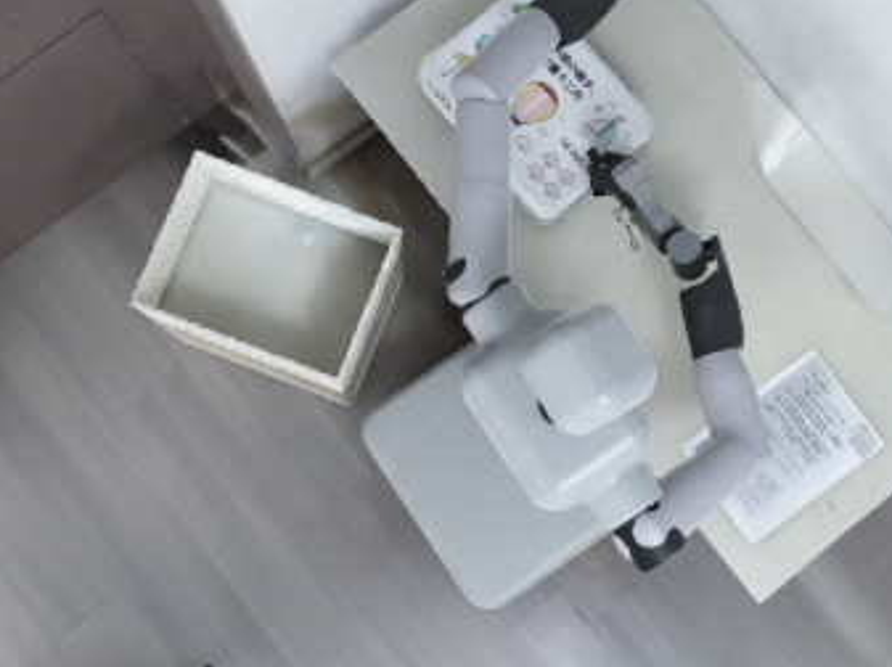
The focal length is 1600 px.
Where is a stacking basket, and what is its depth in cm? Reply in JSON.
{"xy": [210, 273], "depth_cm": 307.4}
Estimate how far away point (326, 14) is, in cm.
273.2
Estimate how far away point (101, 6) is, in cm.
276.3
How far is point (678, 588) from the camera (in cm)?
349.2
